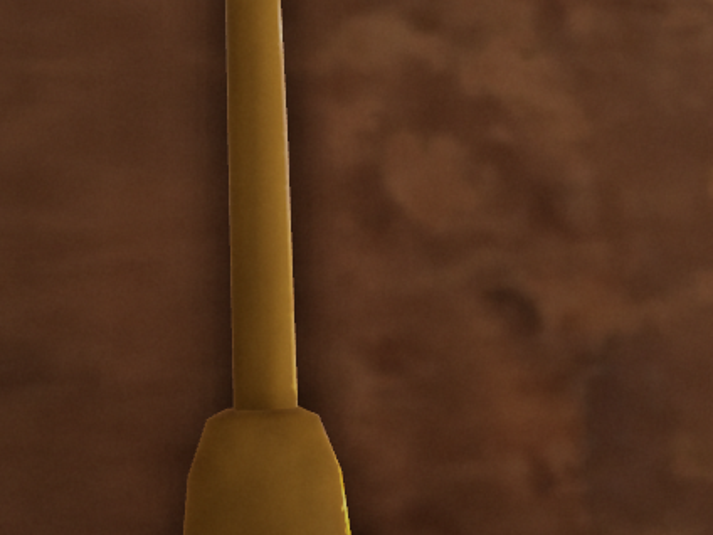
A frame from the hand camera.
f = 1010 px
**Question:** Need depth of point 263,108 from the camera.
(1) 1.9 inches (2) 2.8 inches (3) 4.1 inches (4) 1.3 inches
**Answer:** (3) 4.1 inches

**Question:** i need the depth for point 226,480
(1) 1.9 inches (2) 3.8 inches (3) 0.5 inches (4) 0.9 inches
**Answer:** (2) 3.8 inches

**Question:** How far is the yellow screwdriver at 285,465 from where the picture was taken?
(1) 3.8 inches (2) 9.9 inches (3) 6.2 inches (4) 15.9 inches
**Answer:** (1) 3.8 inches

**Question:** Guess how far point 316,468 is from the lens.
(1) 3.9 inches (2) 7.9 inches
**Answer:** (1) 3.9 inches

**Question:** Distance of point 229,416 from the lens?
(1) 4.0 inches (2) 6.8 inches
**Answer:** (1) 4.0 inches

